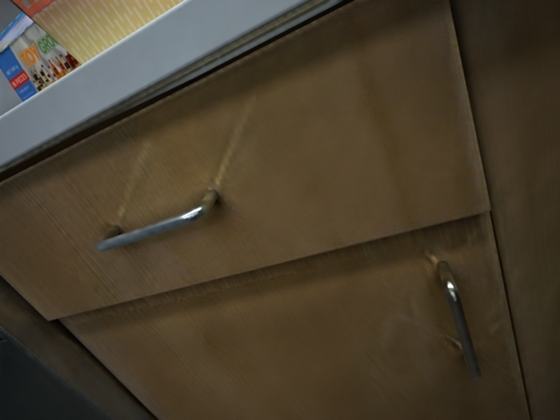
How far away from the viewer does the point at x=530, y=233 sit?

23.7 centimeters.

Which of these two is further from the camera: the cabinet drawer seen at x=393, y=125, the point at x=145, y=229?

The point at x=145, y=229.

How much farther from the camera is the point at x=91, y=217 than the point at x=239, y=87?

7.9 centimeters.

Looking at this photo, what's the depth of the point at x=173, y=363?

39.9 centimeters.

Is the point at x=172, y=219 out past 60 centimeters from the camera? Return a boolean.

False

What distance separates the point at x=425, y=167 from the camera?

21.5 centimeters.

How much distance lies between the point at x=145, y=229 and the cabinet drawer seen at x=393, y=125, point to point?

18.1 centimeters.

